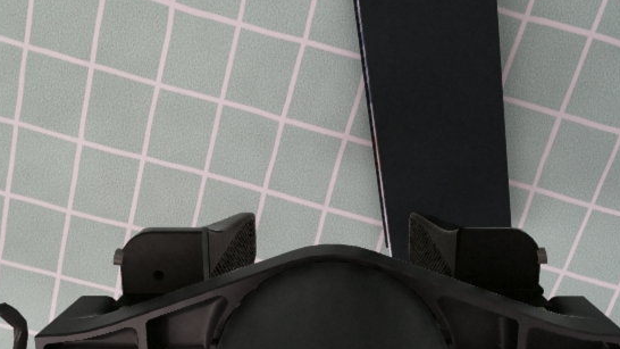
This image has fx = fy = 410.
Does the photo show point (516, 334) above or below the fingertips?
below
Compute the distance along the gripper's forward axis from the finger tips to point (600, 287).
6.6 cm
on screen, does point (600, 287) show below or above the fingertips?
below
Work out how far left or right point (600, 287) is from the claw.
17.4 cm right
